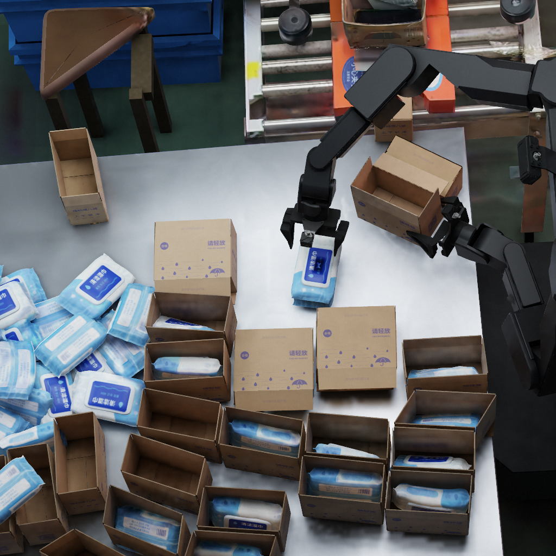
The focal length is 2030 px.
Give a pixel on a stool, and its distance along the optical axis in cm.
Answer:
(75, 44), 505.0 cm

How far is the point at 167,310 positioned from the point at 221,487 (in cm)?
48.2

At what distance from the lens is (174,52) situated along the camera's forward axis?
17.957 ft

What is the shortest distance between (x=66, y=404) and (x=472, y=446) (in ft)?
2.920

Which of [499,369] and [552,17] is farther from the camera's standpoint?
[552,17]

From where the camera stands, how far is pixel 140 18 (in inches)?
199.64

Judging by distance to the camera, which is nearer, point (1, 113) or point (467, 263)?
point (467, 263)

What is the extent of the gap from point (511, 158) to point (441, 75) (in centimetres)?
82.3

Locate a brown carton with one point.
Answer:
(348, 333)

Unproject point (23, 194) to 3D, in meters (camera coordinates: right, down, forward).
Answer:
(-0.594, -0.195, 4.733)

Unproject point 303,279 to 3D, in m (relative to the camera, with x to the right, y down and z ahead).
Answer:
(0.057, 0.003, 4.506)

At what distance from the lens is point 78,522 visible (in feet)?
14.404

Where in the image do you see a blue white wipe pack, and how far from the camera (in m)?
(104, 283), 4.557 m

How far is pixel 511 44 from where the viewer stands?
4.801 metres

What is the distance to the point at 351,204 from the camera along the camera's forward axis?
15.274ft

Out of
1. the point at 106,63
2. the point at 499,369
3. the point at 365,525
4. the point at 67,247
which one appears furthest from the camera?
the point at 106,63

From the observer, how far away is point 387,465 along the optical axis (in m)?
4.280

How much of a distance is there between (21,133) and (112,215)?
3.349ft

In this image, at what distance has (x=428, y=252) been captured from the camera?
447.4 centimetres

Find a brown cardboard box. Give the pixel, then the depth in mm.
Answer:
(273, 365), 4411 mm

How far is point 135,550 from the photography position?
4319 millimetres
